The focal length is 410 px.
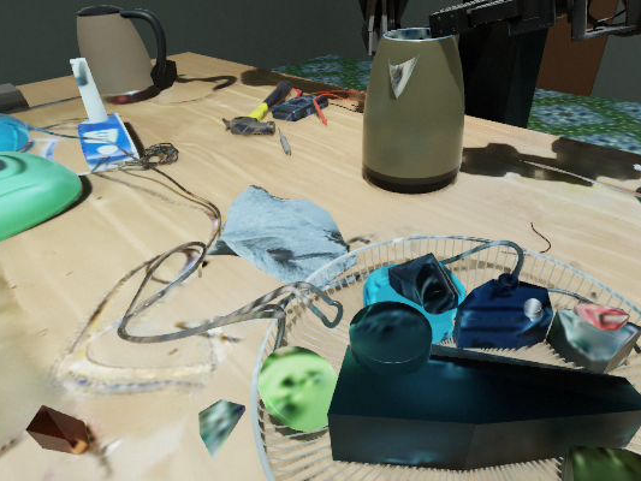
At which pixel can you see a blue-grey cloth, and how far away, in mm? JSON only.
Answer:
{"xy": [302, 235], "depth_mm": 505}

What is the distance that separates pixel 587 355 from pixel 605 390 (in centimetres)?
6.1

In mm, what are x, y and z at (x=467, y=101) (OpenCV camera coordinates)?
(373, -353, 1010)

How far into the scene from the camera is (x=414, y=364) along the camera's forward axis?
10.62 inches

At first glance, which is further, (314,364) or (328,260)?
(328,260)

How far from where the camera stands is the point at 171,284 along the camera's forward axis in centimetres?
44.4

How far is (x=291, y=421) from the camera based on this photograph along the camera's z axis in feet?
0.922

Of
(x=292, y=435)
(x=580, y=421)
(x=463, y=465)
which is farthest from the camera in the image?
(x=292, y=435)

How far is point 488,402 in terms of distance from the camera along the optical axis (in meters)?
0.250

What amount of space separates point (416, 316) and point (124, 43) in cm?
102.7

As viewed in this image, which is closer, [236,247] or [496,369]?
[496,369]

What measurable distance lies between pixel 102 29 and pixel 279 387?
1.014 metres

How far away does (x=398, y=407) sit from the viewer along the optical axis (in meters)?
0.250

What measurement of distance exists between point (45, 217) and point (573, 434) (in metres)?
0.673

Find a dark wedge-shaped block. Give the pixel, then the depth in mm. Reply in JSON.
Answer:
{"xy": [494, 396], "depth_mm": 254}

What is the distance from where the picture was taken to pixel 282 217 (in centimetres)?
55.0

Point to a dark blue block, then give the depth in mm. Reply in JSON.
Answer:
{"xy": [515, 320], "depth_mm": 324}

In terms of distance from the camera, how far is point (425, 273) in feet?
1.196

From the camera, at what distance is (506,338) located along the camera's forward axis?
0.337 metres

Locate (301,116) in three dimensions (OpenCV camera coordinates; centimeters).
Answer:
(-4.0, -26.7, 87.1)

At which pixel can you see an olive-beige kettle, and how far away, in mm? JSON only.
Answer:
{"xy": [413, 140], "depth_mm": 529}
